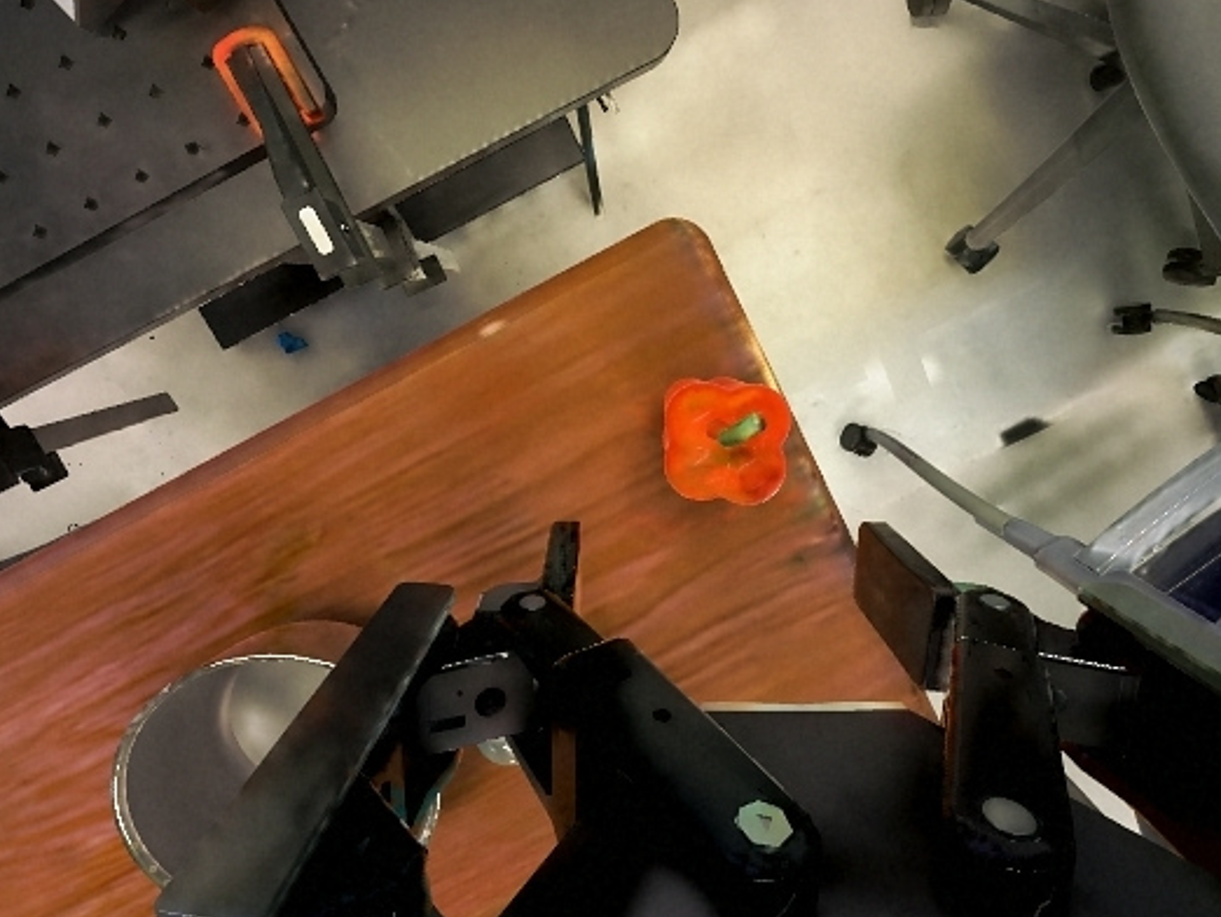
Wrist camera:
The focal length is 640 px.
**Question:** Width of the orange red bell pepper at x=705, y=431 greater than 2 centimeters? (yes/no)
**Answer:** Yes

